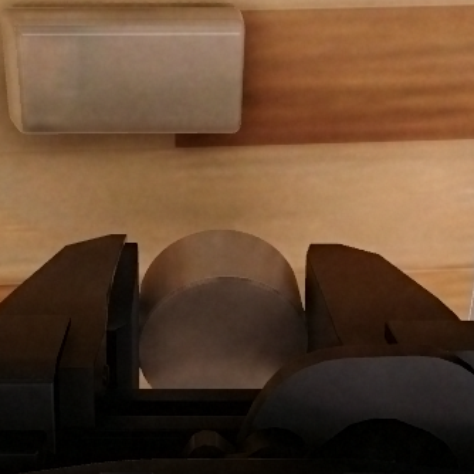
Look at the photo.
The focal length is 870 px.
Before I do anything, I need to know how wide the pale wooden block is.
2.3 centimeters
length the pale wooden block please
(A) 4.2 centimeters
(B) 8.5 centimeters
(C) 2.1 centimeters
(A)
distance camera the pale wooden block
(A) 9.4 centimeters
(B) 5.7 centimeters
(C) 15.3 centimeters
(C)
